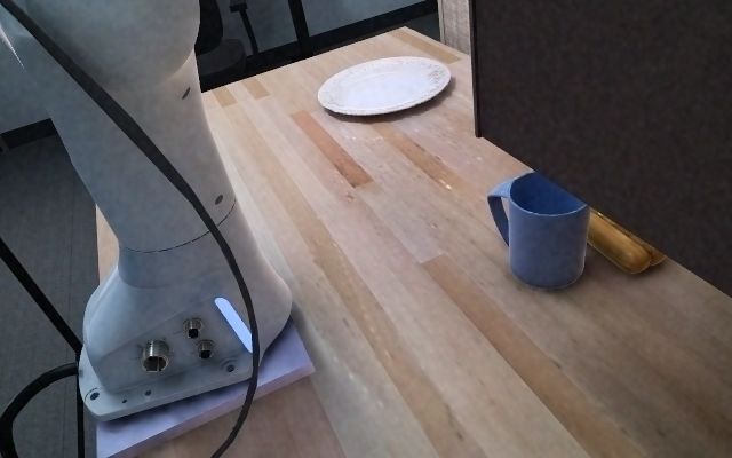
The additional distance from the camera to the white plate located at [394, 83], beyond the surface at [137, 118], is 68 cm.
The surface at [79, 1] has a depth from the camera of 27 cm.
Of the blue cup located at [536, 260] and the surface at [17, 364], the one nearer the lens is the blue cup located at [536, 260].
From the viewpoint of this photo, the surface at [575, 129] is 25 cm away.
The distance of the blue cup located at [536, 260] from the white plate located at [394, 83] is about 61 cm.
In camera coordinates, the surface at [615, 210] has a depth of 24 cm.
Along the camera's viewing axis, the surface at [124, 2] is 28 cm out.
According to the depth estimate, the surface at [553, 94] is 25 cm from the camera.
